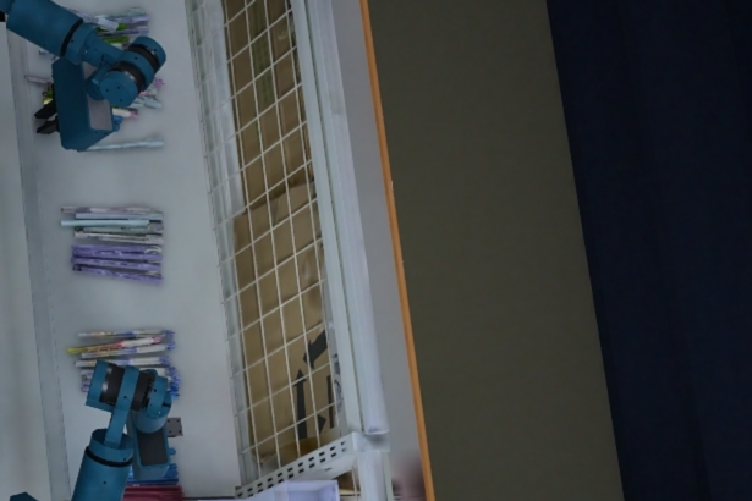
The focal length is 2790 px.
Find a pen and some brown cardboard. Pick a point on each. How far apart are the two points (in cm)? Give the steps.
Pen: pixel (148, 348), depth ≈ 430.6 cm
Brown cardboard: pixel (318, 351), depth ≈ 415.5 cm
Difference across the image ≈ 26.0 cm
Depth difference = 430.6 - 415.5 = 15.1 cm
Distance = √(difference across the image² + depth difference²) = √(26.0² + 15.1²) = 30.1 cm
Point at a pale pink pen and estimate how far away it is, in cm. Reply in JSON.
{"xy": [114, 209], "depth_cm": 435.1}
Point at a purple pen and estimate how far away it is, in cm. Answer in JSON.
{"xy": [76, 247], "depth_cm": 430.2}
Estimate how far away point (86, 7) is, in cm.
444.5
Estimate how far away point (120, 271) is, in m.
4.33
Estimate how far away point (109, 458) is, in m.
3.79
